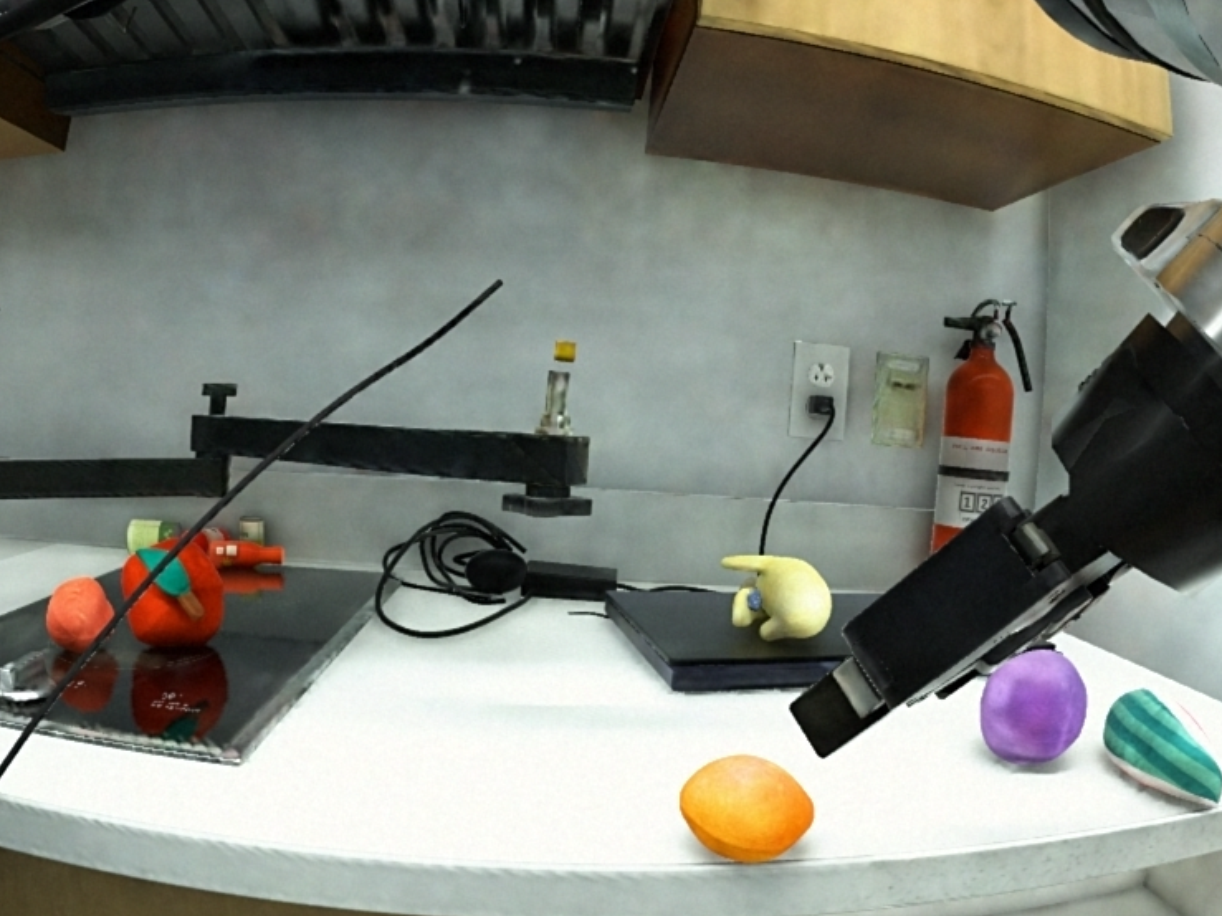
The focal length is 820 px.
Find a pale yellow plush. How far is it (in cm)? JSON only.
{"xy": [782, 591], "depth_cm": 60.4}
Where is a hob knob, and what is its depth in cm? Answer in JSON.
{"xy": [27, 677], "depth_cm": 37.4}
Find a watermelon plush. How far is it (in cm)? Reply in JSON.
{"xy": [1163, 725], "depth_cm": 39.8}
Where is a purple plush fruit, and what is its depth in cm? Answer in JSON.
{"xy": [1044, 691], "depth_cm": 42.1}
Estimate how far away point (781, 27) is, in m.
0.553
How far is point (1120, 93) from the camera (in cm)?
60.1
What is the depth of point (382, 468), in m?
0.413
